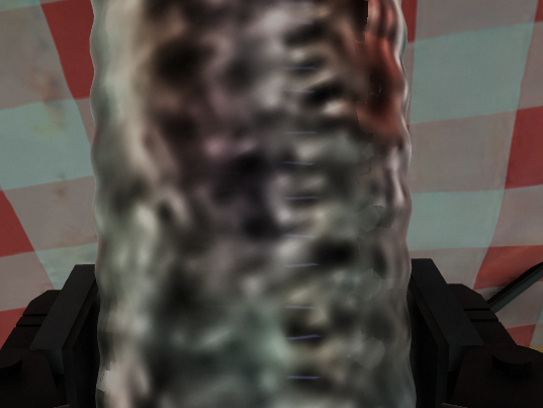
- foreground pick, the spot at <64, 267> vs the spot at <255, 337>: The spot at <255, 337>.
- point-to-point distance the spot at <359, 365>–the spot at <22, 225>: 230mm.
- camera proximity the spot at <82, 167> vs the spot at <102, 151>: The spot at <102, 151>.
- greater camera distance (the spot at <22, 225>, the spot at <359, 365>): The spot at <22, 225>.
